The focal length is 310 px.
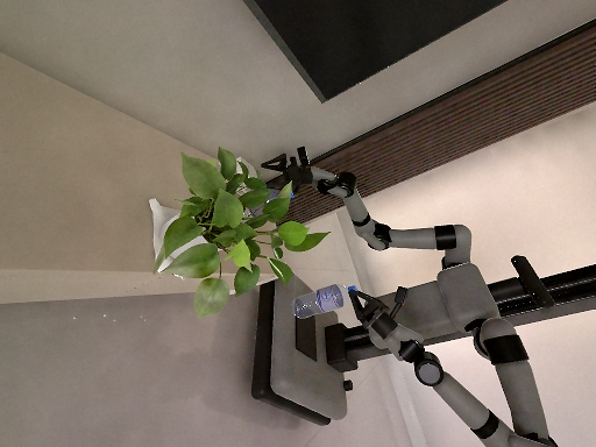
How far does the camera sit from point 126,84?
1.935 feet

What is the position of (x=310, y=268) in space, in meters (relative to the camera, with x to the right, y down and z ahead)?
(0.076, 0.280, 1.965)

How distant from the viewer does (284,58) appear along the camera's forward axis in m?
0.634

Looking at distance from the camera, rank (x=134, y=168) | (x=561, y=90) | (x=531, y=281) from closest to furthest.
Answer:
(x=134, y=168)
(x=531, y=281)
(x=561, y=90)

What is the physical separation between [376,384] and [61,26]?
8.081 feet

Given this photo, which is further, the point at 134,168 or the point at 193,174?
the point at 134,168

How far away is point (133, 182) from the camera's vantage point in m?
0.607

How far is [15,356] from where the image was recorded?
58.3cm

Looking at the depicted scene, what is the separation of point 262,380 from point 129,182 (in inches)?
29.71

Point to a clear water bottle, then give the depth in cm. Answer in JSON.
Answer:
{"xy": [333, 299], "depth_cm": 85.5}

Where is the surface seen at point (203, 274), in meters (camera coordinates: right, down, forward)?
(-0.134, 0.071, 0.444)

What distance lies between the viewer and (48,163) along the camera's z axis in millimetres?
476

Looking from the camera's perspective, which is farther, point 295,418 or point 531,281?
point 295,418

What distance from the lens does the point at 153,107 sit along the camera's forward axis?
26.03 inches

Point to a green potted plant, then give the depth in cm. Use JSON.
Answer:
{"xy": [186, 234], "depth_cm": 45.4}

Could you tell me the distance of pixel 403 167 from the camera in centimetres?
129.9

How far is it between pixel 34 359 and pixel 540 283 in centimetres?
128.6

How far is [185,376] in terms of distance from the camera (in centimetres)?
88.7

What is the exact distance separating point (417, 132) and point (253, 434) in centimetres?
113.7
